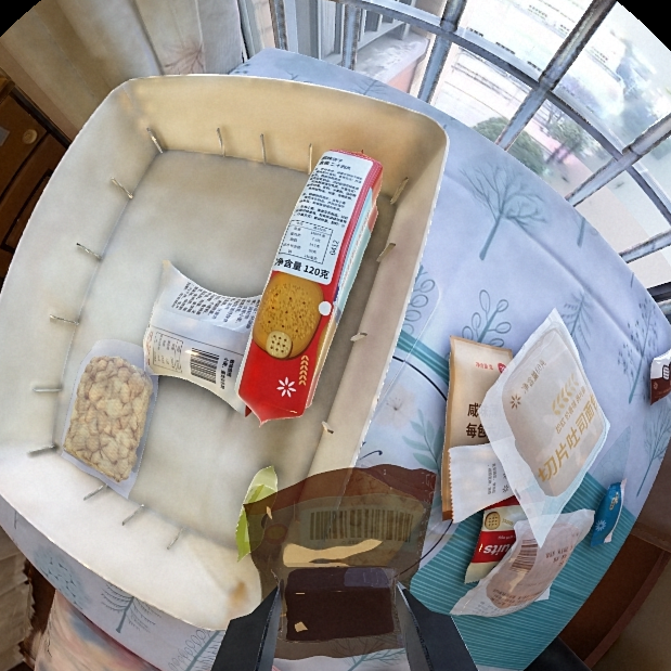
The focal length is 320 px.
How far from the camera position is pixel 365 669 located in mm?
180

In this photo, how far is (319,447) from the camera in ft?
0.662

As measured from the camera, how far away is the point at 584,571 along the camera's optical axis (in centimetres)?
20.0

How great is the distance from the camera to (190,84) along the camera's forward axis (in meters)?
0.161

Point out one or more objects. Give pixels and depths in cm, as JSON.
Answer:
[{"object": "translucent brown packet", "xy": [296, 544], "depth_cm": 9.2}, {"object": "red biscuit pack", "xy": [283, 377], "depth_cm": 15.5}]

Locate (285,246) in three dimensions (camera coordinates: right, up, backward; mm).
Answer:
(-26, 48, -164)

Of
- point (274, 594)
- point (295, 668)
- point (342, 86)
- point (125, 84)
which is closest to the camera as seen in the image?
point (274, 594)

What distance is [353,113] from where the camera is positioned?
0.547ft

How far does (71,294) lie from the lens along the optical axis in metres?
0.197

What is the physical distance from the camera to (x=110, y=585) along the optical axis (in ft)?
0.593

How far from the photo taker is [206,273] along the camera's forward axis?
22.2cm

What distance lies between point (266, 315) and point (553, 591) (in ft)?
1.243

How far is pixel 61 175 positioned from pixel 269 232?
17.0 cm

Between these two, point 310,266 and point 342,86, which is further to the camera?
point 342,86

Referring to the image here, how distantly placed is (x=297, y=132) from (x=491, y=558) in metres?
0.359

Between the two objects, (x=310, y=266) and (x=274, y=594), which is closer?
(x=274, y=594)

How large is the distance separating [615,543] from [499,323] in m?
0.308

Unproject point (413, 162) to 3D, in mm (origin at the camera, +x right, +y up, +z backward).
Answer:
(52, 117, -189)
